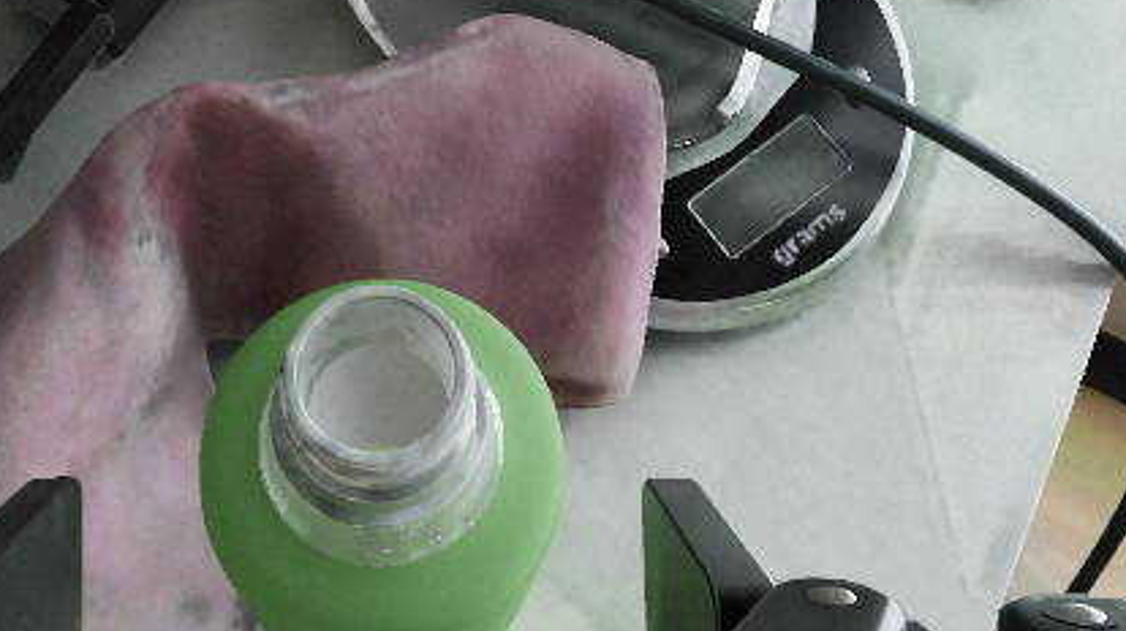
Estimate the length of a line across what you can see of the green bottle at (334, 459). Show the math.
Physical size: about 6.3 cm
Edge pixels: (212, 398), (543, 564)
Apparent size = sqrt((543 - 212)^2 + (564 - 398)^2) = 370 px
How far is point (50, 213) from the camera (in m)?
0.319
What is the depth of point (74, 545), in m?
0.147
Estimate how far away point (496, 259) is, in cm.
35.1
